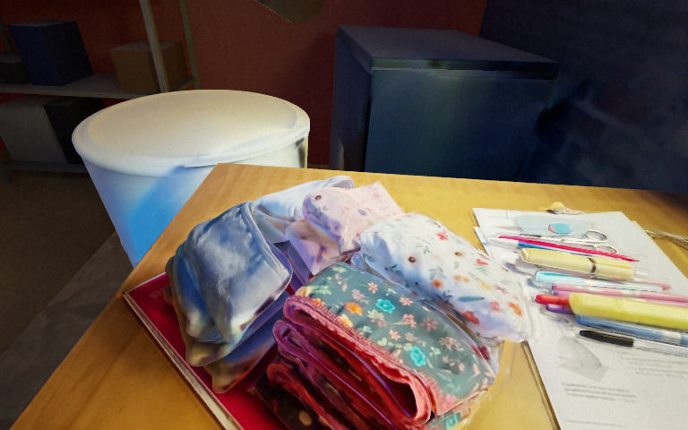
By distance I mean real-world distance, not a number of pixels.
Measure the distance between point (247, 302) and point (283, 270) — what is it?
0.032m

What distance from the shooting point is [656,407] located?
0.911 feet

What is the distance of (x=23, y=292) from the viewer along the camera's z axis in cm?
130.1

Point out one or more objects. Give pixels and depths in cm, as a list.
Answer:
- blue-grey folded garment (187, 288): 26.7 cm
- pink floral folded garment (345, 213): 29.1 cm
- white floral folded garment (461, 270): 25.8 cm
- dark floral garment (326, 414): 22.1 cm

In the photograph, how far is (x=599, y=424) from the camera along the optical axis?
0.264m

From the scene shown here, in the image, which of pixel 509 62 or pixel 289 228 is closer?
pixel 289 228

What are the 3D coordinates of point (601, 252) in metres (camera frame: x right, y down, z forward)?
(0.318, 0.046, 0.426)

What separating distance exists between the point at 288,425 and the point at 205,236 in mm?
157

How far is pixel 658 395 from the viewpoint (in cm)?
28.6

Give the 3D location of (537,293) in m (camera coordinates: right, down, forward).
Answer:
(0.210, 0.085, 0.375)

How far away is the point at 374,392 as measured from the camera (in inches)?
7.78

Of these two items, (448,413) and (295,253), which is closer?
(448,413)

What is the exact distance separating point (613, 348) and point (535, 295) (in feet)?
0.251

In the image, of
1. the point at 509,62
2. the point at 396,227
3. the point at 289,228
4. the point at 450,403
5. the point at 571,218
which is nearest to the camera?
the point at 450,403

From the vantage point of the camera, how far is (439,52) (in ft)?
3.554

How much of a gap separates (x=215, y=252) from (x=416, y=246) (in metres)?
0.160

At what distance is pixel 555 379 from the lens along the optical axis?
0.293 metres

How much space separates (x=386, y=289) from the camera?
0.826ft
